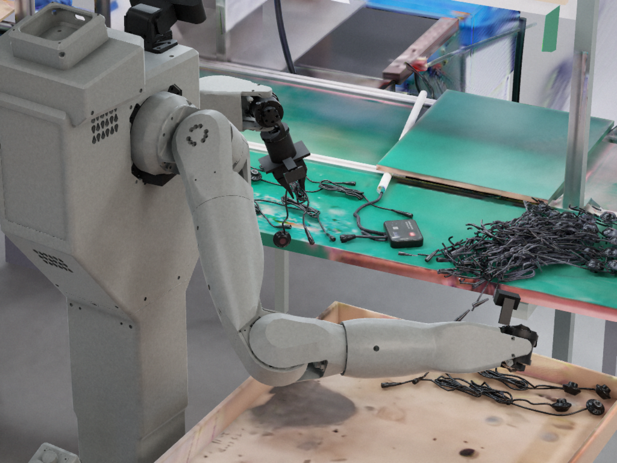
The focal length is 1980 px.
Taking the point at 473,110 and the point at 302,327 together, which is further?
the point at 473,110

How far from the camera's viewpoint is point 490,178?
4.642m

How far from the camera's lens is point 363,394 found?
4.084 metres

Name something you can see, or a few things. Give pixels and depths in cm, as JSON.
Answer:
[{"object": "white tube", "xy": [408, 125], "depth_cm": 494.7}, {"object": "green flat board", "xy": [506, 132], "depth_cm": 489.5}, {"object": "black control box", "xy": [395, 233], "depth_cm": 442.5}, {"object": "black cable accessory", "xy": [567, 388], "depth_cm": 406.9}]

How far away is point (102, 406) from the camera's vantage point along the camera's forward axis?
3952 millimetres

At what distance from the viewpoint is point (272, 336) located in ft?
11.069

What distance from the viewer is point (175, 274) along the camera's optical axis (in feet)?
12.670

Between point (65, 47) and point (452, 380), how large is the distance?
1172 mm

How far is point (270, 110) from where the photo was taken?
4082mm

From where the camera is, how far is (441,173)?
15.295ft

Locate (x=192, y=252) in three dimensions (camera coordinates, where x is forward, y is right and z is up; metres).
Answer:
(3.892, -0.228, -0.041)

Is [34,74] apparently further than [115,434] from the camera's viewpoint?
No

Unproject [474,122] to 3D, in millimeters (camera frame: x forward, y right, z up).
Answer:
(4948, 415, 274)

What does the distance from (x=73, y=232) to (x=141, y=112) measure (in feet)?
0.840

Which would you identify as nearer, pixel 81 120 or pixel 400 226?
pixel 81 120

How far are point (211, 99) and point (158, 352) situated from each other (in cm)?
56.5

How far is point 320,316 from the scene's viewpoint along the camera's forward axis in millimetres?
4279

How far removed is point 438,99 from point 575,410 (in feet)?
4.190
